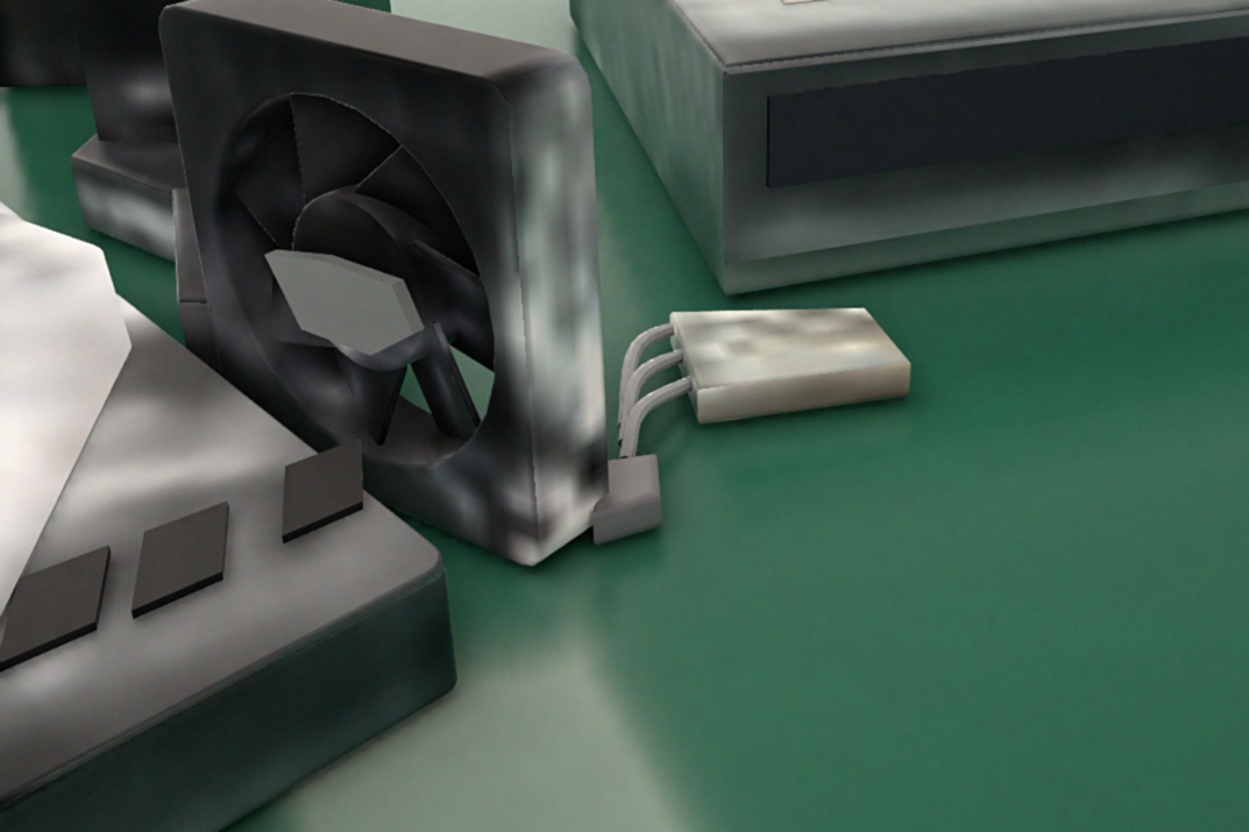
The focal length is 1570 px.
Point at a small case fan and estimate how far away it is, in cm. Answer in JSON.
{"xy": [377, 264], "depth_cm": 19.6}
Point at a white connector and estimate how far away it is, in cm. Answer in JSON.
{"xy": [709, 346], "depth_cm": 24.3}
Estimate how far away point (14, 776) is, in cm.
14.1
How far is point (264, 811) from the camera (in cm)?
16.3
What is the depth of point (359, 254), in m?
0.197
